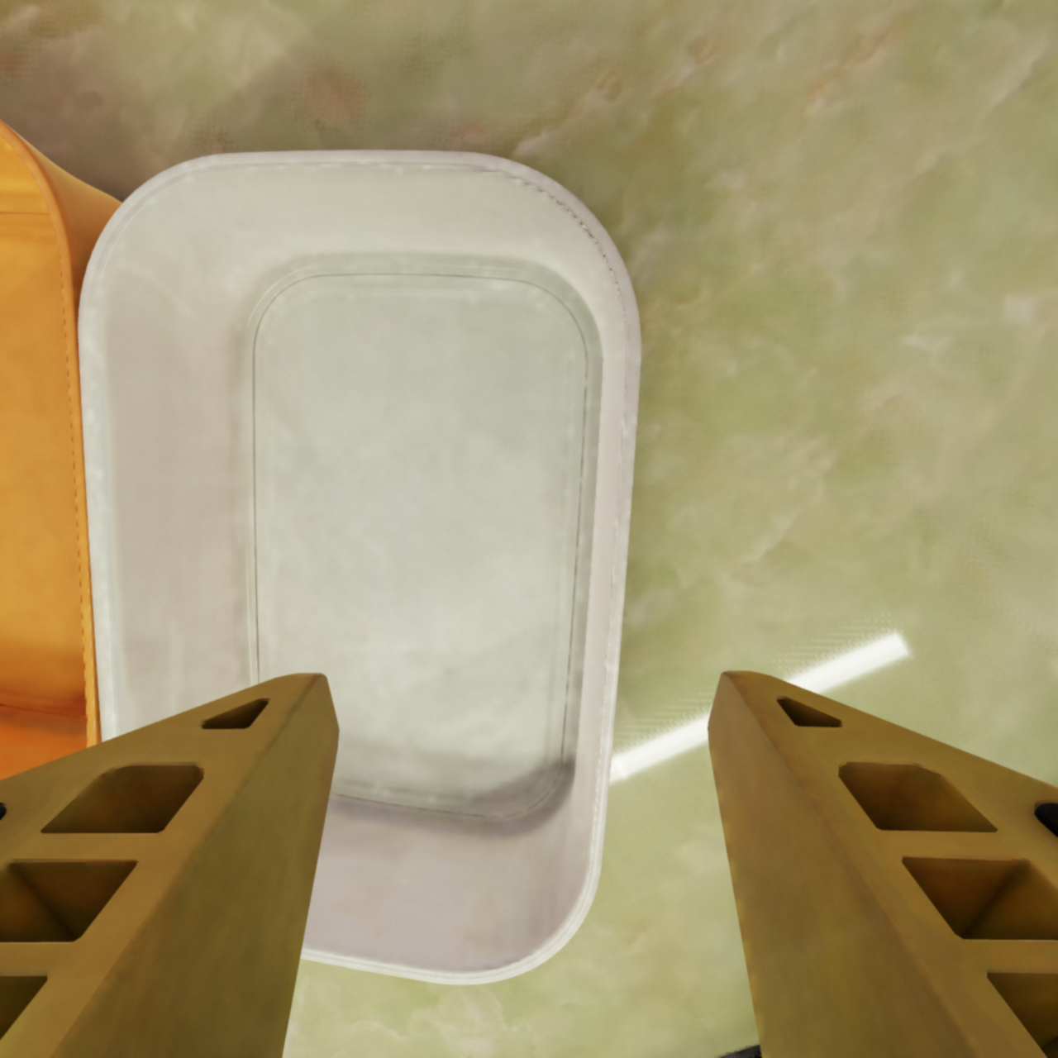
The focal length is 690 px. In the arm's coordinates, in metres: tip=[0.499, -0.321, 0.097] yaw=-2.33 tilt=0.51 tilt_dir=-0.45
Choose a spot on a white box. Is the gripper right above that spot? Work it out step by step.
White box: at (393, 479)
Where the gripper would land: (596, 537)
Offset right in the image ≈ -0.080 m
Offset up in the image ≈ 0.014 m
Image right, in the arm's axes = (cos(yaw), sin(yaw)) = (cos(-2.33), sin(-2.33)) = (-0.688, -0.725)
Image up, in the arm's axes = (-sin(yaw), cos(yaw)) = (0.725, -0.688)
Move = offset right × image right + offset up × image up = -0.080 × (-0.688, -0.725) + 0.014 × (0.725, -0.688) = (0.065, 0.048) m
Target = tip + move = (0.499, -0.321) + (0.065, 0.048) = (0.564, -0.273) m
Distance to move = √(0.065² + 0.048²) = 0.081 m
Lined up (within 0.02 m)? 0.081 ≥ 0.02, so no
